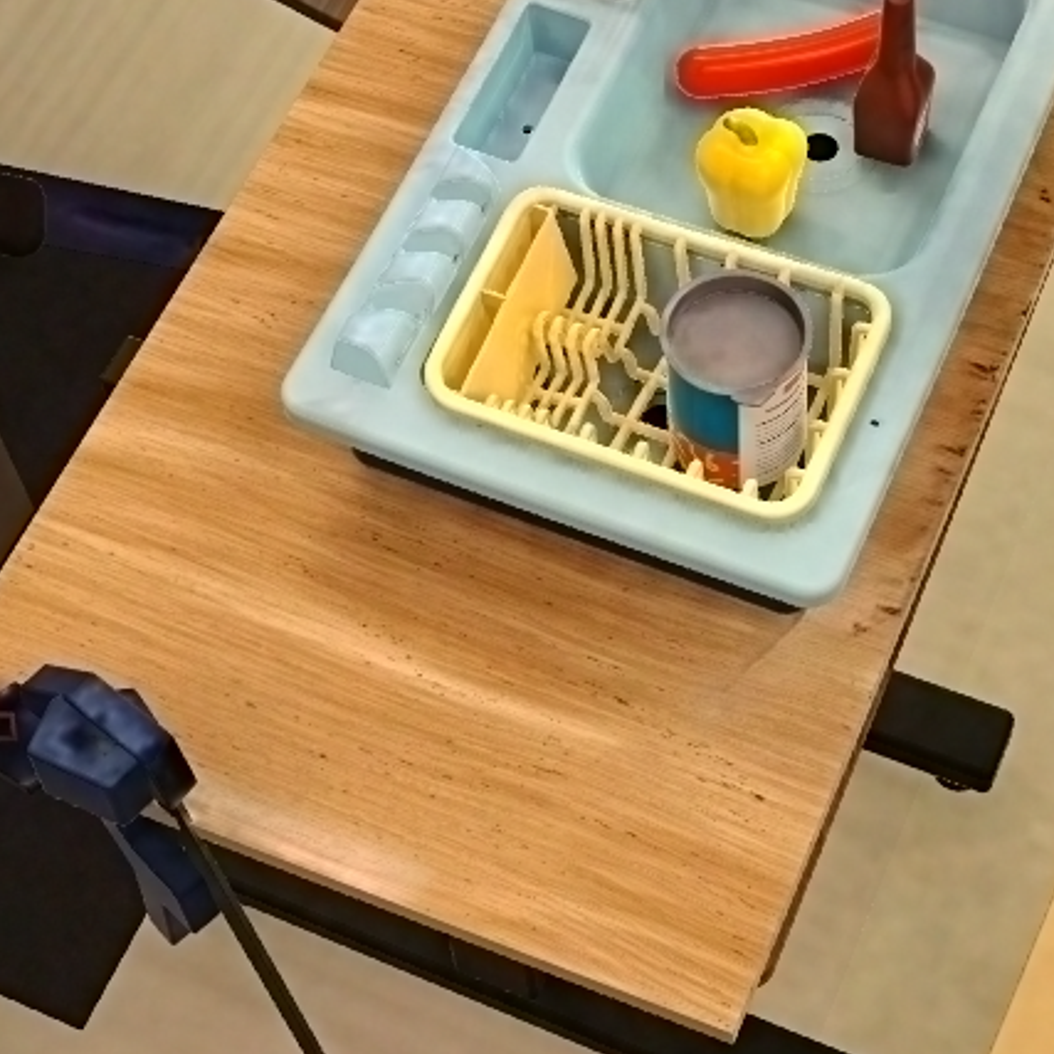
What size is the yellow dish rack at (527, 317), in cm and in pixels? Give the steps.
Physical span ≈ 18.6 cm
Edge pixels: (466, 282), (852, 416)
Apparent span = √((852 − 466)² + (416 − 282)²) = 409 px
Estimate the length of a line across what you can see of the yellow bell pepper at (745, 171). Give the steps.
Physical span ≈ 6.1 cm
Edge pixels: (727, 229), (765, 113)
Apparent span = √((765 − 727)² + (229 − 113)²) = 122 px
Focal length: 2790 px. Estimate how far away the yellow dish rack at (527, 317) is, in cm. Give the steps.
Distance = focal length × physical span / apparent span = 2790 × 18.6 / 409 = 126.9 cm
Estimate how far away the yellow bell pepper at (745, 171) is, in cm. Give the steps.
Distance = focal length × physical span / apparent span = 2790 × 6.1 / 122 = 139.5 cm
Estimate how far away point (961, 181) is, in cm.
129.1
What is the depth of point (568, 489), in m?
1.208
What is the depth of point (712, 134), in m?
1.315
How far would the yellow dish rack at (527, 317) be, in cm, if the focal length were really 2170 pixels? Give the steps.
Distance = focal length × physical span / apparent span = 2170 × 18.6 / 409 = 98.7 cm
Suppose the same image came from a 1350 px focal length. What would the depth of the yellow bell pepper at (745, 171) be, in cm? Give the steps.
Distance = focal length × physical span / apparent span = 1350 × 6.1 / 122 = 67.5 cm
